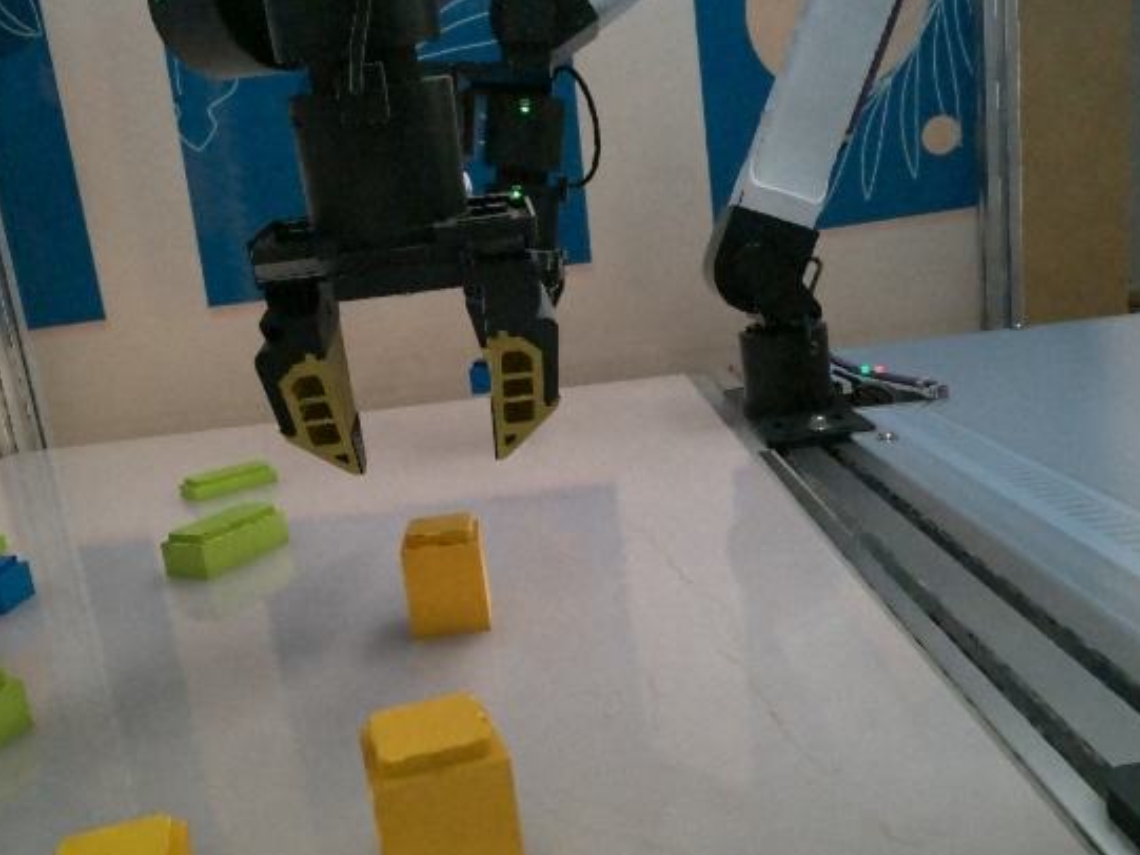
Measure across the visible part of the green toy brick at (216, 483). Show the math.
Real size ≈ 6.8 cm
Endpoints: (181, 492), (273, 469)
Size in the image = sqrt((273 - 181)^2 + (492 - 469)^2) = 95 px
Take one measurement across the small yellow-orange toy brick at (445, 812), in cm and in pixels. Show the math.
Real size ≈ 3.2 cm
Endpoints: (375, 825), (515, 801)
Size in the image = sqrt((515 - 375)^2 + (825 - 801)^2) = 142 px
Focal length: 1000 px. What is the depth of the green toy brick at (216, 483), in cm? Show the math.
Distance from the camera = focal length * real size / size in the image = 1000 * 6.8 / 95 = 71.6 cm
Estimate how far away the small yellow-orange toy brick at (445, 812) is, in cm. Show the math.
Distance from the camera = focal length * real size / size in the image = 1000 * 3.2 / 142 = 22.5 cm
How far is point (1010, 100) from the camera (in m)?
0.94
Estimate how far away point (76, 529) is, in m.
0.68
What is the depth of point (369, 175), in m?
0.33
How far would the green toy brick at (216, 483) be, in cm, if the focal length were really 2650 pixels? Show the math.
Distance from the camera = focal length * real size / size in the image = 2650 * 6.8 / 95 = 189.7 cm
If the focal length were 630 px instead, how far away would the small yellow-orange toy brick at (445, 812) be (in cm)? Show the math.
Distance from the camera = focal length * real size / size in the image = 630 * 3.2 / 142 = 14.2 cm
